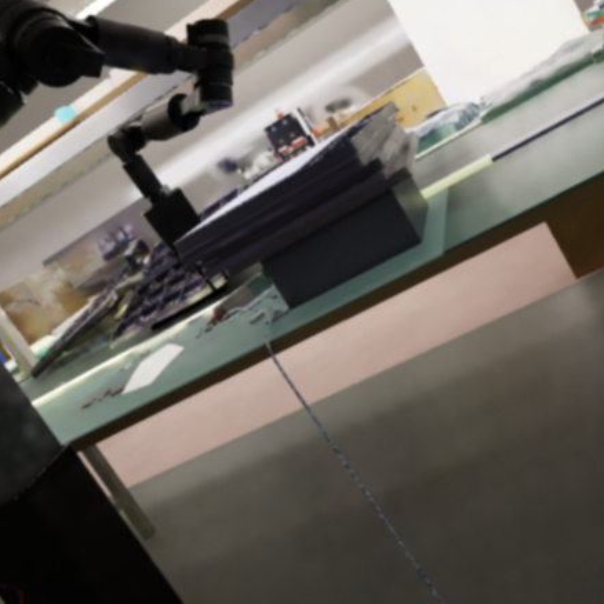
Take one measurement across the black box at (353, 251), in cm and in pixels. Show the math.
Physical size ≈ 10.0 cm
Edge pixels: (336, 219), (365, 271)
Apparent size = √((365 − 336)² + (271 − 219)²) = 60 px
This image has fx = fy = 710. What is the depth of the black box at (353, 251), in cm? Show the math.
Depth = focal length × physical size / apparent size = 710 × 10.0 / 60 = 118.3 cm
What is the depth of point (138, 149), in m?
1.50
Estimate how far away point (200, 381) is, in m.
1.18
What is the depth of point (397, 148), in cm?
133.2
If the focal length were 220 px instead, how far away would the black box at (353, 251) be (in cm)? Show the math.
Depth = focal length × physical size / apparent size = 220 × 10.0 / 60 = 36.7 cm
